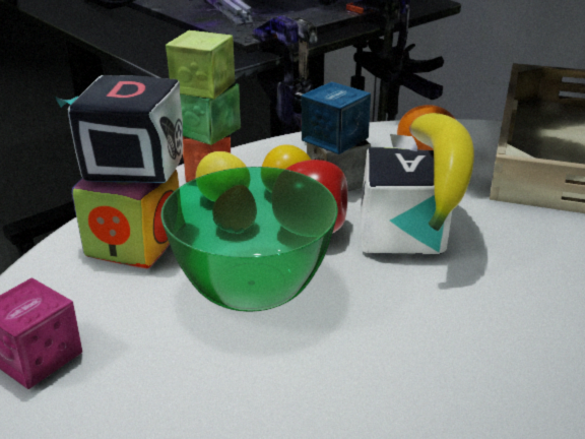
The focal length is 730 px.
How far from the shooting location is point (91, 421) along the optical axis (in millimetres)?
529

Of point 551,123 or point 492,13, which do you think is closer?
point 551,123

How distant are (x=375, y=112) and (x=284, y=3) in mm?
1319

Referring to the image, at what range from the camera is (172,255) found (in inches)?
27.99

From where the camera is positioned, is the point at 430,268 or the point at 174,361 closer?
the point at 174,361

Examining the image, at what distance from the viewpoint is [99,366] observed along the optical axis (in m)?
0.58

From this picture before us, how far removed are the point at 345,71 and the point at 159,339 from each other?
7.039 feet

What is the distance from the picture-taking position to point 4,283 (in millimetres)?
673

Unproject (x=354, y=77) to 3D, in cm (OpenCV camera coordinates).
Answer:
(10.6, -24.2, 124.8)

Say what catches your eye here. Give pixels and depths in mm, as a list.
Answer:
- green bowl (226, 238): 698 mm
- pink block (37, 322): 541 mm
- blue box (340, 117): 752 mm

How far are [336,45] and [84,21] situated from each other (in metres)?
0.42

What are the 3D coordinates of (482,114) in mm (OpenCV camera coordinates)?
(527, -291, 2040)

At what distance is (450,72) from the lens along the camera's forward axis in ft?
6.95

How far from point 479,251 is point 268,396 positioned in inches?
11.00

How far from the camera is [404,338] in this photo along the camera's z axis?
1.992ft

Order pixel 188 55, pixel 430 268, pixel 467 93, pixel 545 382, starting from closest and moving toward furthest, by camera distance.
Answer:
pixel 545 382, pixel 430 268, pixel 188 55, pixel 467 93

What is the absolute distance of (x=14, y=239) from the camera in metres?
1.91

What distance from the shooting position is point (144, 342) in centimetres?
60.2
